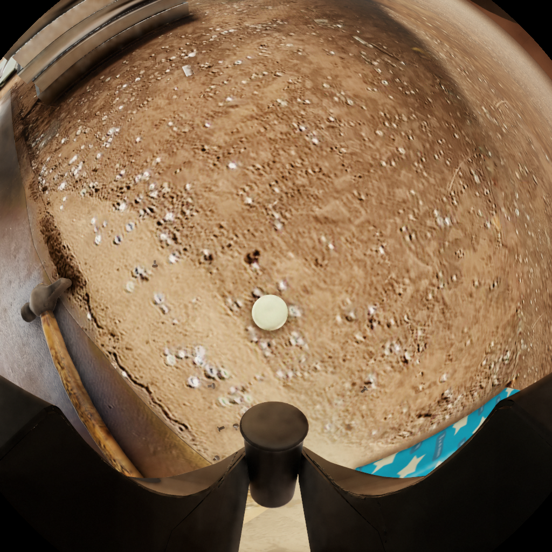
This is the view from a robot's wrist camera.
The round pale green disk at <270, 319> — how far ahead of the fingertips along the approach axis? I need it in millimetres.
141
how far do the fingers have to go forward to get to the hammer at <109, 447>
I need it in millimetres.
57
Is the target, the hammer at <109, 447>, left or right of where the fingers are?
left
Follow the gripper's pointing line: does it get within 30 millimeters of the round pale green disk at <270, 319>? Answer yes or no.
yes
